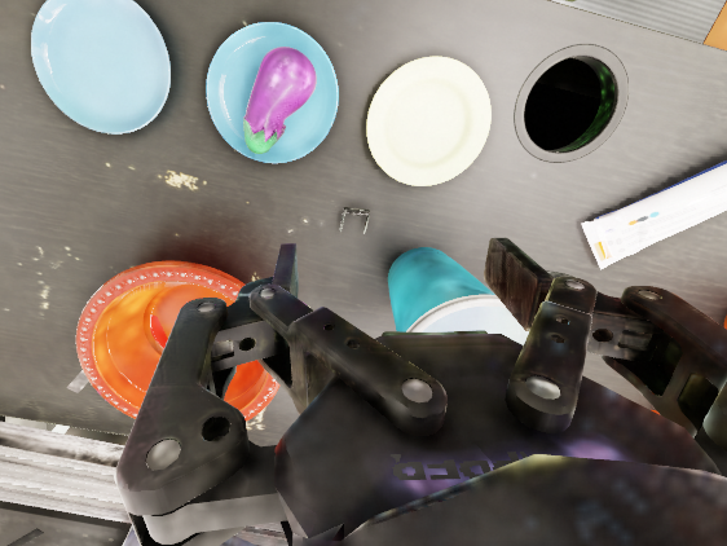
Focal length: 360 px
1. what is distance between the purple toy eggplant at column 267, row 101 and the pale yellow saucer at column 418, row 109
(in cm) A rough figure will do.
12 cm
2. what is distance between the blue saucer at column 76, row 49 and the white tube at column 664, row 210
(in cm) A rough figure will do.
48 cm
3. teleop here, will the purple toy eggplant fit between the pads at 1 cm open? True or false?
false
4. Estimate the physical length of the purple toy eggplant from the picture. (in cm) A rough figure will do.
8 cm
